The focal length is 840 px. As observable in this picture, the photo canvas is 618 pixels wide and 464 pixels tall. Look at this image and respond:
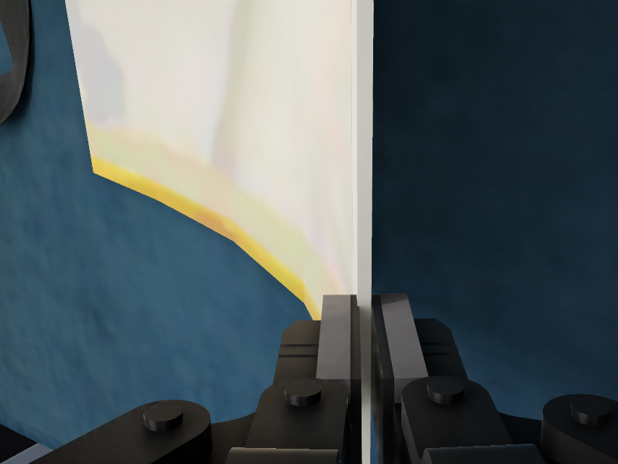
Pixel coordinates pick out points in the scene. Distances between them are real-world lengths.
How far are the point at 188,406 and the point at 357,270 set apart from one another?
0.043 metres

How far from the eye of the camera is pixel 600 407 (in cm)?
10.8

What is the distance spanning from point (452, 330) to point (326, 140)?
2.93 inches

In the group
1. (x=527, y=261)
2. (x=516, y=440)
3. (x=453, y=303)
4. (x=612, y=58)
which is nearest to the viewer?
(x=516, y=440)

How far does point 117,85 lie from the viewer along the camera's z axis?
0.297 meters

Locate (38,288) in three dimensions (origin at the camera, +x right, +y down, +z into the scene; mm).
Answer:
(-127, 26, 399)

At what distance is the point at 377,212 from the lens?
242 mm

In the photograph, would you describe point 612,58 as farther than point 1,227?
No

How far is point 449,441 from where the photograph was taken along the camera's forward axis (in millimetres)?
104

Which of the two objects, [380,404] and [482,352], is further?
[482,352]

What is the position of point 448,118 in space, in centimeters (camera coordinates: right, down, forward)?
(3.6, -2.9, 21.5)

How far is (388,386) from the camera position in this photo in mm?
123

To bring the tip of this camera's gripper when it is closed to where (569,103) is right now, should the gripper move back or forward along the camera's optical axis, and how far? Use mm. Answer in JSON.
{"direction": "forward", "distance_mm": 38}

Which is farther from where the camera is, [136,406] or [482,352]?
[136,406]

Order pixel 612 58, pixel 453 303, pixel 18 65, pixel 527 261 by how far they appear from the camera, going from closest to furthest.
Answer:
1. pixel 612 58
2. pixel 527 261
3. pixel 453 303
4. pixel 18 65

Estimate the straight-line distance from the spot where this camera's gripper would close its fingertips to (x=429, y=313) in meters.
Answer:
0.089

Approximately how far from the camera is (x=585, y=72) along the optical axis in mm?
187

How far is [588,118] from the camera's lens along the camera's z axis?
0.623 ft

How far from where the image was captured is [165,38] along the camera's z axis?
10.47 inches

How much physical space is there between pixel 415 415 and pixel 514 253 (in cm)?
11.3

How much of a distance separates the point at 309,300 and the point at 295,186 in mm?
33

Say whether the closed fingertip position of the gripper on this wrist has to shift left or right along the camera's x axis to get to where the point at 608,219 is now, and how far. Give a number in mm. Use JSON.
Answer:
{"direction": "right", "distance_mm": 59}

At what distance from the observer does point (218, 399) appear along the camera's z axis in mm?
327

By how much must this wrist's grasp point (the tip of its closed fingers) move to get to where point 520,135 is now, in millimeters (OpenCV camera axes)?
(41, -46, 49)

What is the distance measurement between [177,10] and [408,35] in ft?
0.258

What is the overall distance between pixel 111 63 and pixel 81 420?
196 millimetres

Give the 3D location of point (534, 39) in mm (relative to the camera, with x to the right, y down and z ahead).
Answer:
(52, -44, 193)
